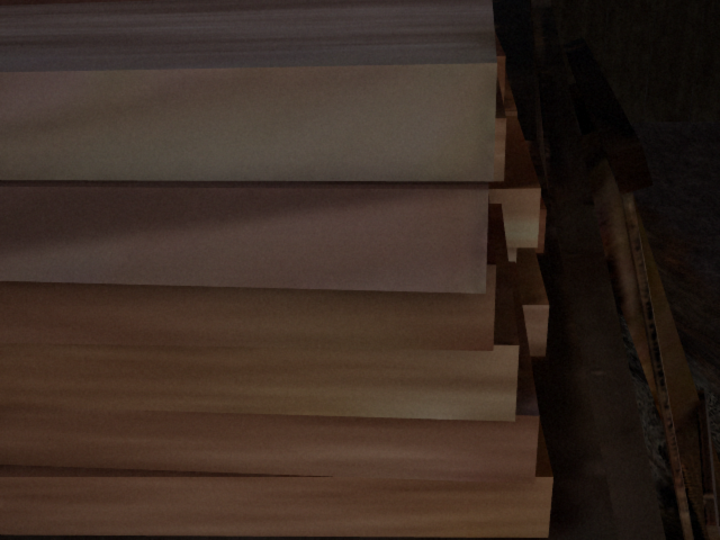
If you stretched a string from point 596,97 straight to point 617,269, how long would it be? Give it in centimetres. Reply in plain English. The actual distance between point 596,97 and point 617,269 is close to 12.6 centimeters.
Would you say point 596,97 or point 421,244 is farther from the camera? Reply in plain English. Of point 596,97 and point 421,244, the one with the larger depth is point 596,97.
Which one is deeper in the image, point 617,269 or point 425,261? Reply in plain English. Between point 617,269 and point 425,261, the one that lies farther from the camera is point 617,269.
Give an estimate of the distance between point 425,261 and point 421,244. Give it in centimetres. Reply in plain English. The segment joining point 425,261 and point 421,244 has a length of 0.3 centimeters.
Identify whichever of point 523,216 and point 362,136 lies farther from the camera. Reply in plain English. Between point 523,216 and point 362,136, the object deeper in the scene is point 523,216.
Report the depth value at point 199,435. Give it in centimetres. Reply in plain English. Relative to the camera, point 199,435 sits at a depth of 17.9 centimeters.
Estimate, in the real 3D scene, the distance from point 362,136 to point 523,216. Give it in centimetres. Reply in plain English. The straight-line distance between point 362,136 and point 523,216 is 11.5 centimeters.
